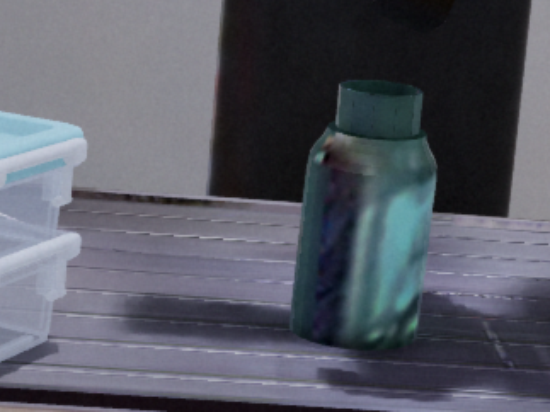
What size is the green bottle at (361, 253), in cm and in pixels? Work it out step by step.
Actual size ≈ 11.0 cm
Endpoints: (350, 348), (382, 81)
Size in pixels = √((382 - 350)² + (348 - 81)²) = 269 px
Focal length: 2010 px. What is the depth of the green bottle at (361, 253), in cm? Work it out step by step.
Depth = focal length · actual size / size in pixels = 2010 · 11.0 / 269 = 82.2 cm
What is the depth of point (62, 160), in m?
0.751
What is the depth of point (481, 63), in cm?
115.9
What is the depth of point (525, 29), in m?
1.173
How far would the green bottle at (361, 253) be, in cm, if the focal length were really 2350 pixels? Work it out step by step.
Depth = focal length · actual size / size in pixels = 2350 · 11.0 / 269 = 96.1 cm
